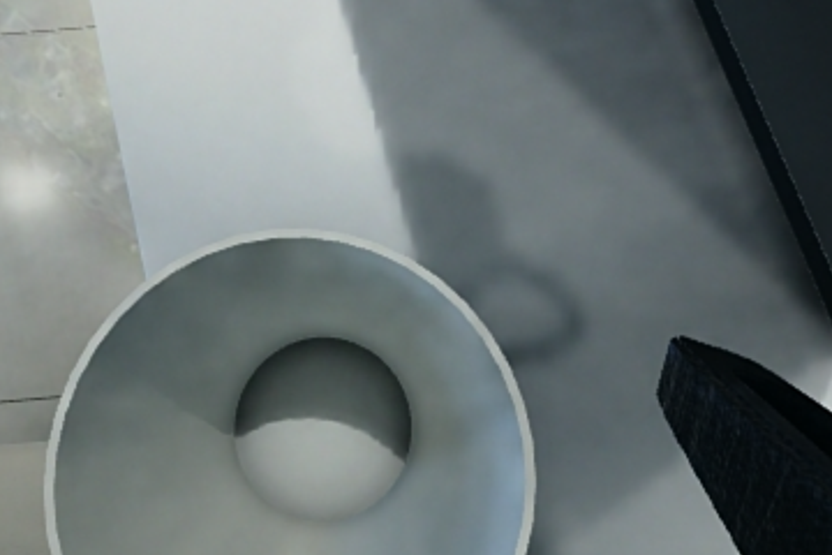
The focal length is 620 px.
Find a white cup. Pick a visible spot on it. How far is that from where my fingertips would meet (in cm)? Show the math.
Where the fingertips would meet: at (321, 375), depth ≈ 8.7 cm
White cup: at (361, 459), depth ≈ 18.1 cm
Forward = object depth - fingertip depth = 18.1 - 8.7 = 9.4 cm
Right of the fingertips ≈ 0.6 cm
Down from the fingertips ≈ 4.3 cm
Straight-line distance = sqrt(forward^2 + right^2 + down^2) = sqrt(9.4^2 + 0.6^2 + 4.3^2) = 10.4 cm
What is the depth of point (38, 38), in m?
1.04
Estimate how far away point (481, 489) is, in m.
0.12
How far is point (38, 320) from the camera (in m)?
0.94
